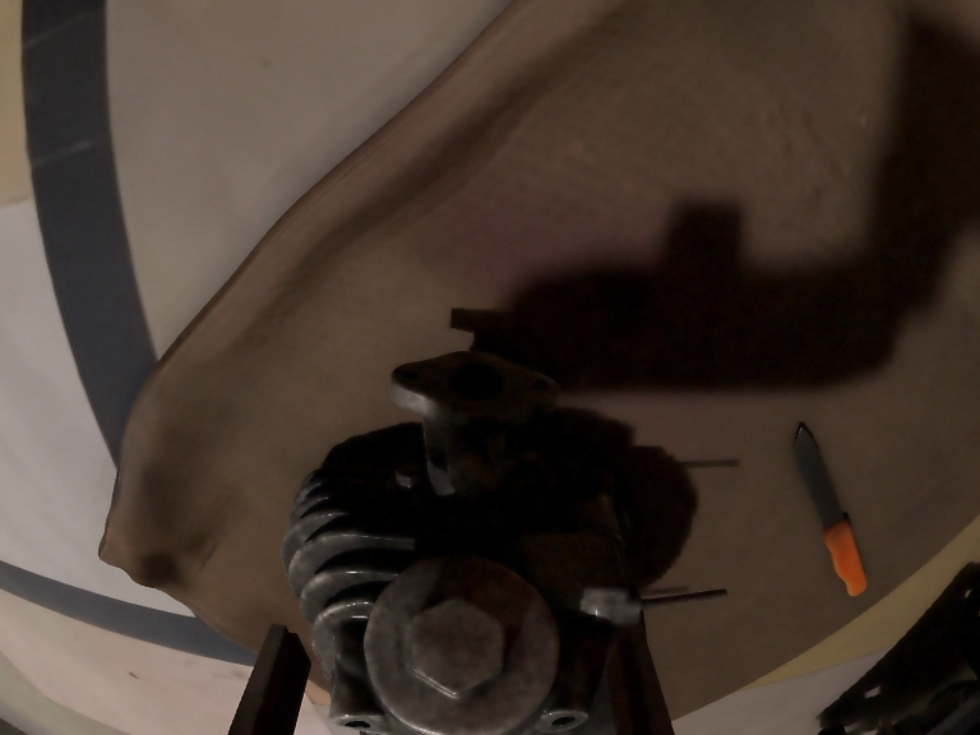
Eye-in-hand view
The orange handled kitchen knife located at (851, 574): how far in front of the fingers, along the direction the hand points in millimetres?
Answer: 110 mm.
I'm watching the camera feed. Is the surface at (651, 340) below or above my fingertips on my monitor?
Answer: Above.
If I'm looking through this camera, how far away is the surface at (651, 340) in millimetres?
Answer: 198 mm.
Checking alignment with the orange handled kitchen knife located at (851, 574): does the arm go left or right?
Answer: Right.
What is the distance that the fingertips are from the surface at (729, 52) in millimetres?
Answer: 211 mm.
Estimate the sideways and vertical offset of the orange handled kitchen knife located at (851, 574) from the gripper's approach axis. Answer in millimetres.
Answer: 257 mm right, 137 mm down.
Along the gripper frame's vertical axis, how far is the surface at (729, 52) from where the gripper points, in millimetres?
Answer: 146 mm up.
